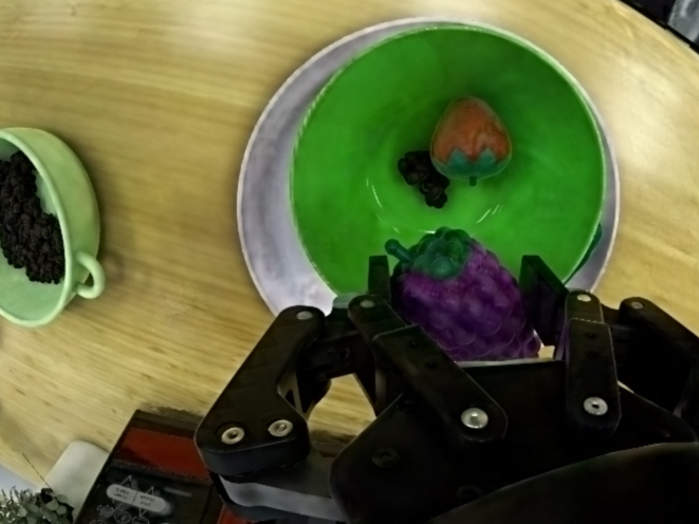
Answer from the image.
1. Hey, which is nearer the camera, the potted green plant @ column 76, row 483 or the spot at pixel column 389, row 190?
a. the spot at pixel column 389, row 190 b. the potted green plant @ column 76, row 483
a.
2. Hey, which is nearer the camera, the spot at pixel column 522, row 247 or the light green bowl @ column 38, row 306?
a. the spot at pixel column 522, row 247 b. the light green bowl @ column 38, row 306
a.
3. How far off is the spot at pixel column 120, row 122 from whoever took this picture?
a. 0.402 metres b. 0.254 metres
b.
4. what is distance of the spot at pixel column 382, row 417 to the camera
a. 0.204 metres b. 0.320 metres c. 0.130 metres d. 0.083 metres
d.
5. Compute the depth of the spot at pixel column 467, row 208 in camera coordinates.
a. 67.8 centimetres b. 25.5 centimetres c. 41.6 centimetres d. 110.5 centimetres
b.
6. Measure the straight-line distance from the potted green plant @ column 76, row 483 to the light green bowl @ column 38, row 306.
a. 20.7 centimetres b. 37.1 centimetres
a.
